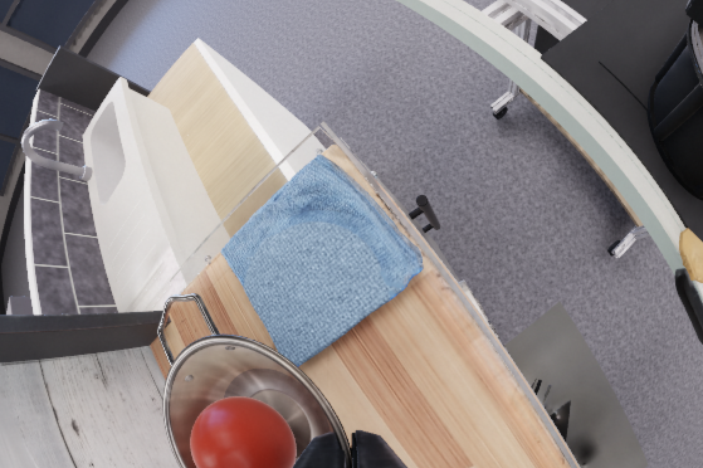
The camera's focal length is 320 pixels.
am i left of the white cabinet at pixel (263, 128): No.
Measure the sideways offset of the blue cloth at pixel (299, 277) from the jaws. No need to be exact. Lining my fingers up with the blue cloth at pixel (299, 277) takes a sideways move of 0.03 m to the left.
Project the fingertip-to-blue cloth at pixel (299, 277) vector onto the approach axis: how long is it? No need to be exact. Ignoring sideways offset, the blue cloth at pixel (299, 277) is ahead of the fingertips along the gripper's pointing direction by 0.08 m.
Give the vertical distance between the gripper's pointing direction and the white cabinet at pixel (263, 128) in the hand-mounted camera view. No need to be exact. In the gripper's frame, the white cabinet at pixel (263, 128) sits relative to its pointing line, up or down, at 0.26 m up.
